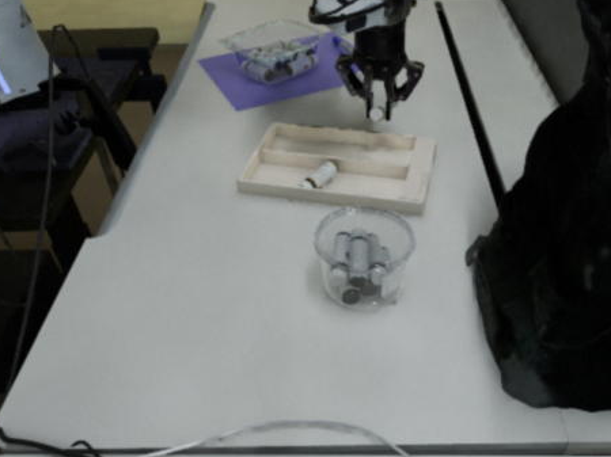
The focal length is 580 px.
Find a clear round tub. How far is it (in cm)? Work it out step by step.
Position in the image: (363, 293)
Opposite edges: (324, 282), (404, 285)
Apparent size = √((404 − 324)² + (285 − 282)²) = 80 px
Actual size ≈ 9.9 cm
Distance from the camera = focal length × actual size / apparent size = 580 × 9.9 / 80 = 71.8 cm
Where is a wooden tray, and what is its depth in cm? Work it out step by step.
Position in the image: (276, 168)
Opposite edges: (252, 155), (431, 177)
Apparent size = √((431 − 252)² + (177 − 155)²) = 180 px
Actual size ≈ 29.2 cm
Distance from the camera = focal length × actual size / apparent size = 580 × 29.2 / 180 = 94.1 cm
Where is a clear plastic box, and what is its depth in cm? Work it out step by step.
Position in the image: (253, 49)
Opposite edges: (237, 64), (324, 33)
Apparent size = √((324 − 237)² + (64 − 33)²) = 92 px
Actual size ≈ 18.8 cm
Distance from the camera = focal length × actual size / apparent size = 580 × 18.8 / 92 = 118.5 cm
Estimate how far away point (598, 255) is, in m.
0.53
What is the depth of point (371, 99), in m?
0.93
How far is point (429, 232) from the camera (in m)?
0.83
